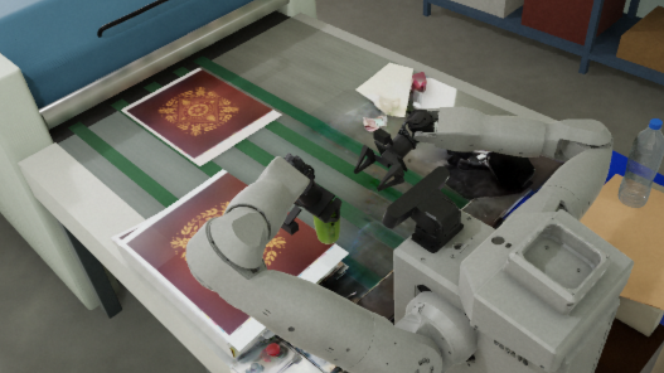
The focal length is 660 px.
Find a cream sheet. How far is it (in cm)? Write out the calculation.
Position in the image: (397, 82)
Opposite edges: (362, 83), (409, 93)
Size in pixels = √((409 − 362)² + (93 − 83)²) = 48 px
Actual size ≈ 19.1 cm
Depth = focal length × actual size / size in pixels = 660 × 19.1 / 48 = 262.6 cm
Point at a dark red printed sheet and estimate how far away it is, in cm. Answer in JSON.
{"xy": [226, 111], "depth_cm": 250.4}
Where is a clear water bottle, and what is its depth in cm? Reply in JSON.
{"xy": [643, 159], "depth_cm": 178.8}
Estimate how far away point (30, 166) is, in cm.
235.5
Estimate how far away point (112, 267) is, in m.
2.11
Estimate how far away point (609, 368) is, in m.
1.67
